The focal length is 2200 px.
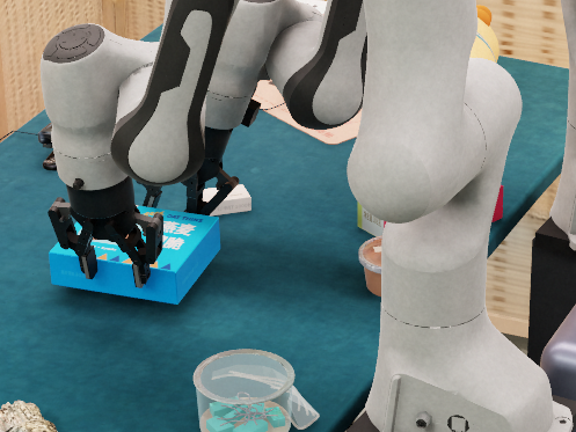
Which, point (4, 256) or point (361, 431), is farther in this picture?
point (4, 256)

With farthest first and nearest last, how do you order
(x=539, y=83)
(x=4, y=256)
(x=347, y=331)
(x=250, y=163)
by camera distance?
(x=539, y=83), (x=250, y=163), (x=4, y=256), (x=347, y=331)

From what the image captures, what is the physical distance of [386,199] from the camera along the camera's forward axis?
7.030 ft

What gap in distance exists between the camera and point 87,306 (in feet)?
8.633

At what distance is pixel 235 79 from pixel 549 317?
1.766 feet

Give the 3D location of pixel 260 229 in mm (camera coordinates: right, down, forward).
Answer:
(-35, 18, 2793)

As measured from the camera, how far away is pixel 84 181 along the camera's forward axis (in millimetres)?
2442

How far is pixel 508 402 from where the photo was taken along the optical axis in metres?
2.289

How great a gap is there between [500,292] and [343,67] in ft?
4.653

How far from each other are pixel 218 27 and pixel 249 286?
50.4 cm

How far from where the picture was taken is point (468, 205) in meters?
2.266

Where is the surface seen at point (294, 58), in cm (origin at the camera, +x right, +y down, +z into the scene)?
(0.8, -18.3, 255.6)

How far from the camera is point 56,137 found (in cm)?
243.0

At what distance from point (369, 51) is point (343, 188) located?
71.8cm

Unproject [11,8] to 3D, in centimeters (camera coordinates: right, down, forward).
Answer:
(-45.1, -33.7, 356.9)

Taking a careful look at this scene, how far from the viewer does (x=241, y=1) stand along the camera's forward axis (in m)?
2.531

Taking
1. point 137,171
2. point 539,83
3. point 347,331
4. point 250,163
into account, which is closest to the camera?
point 137,171

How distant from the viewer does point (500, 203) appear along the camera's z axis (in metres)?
2.795

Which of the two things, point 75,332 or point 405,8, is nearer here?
point 405,8

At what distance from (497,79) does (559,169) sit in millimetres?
719

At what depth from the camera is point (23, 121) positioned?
3.675 meters

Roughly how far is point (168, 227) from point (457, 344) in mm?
505

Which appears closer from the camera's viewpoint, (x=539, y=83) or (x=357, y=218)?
(x=357, y=218)
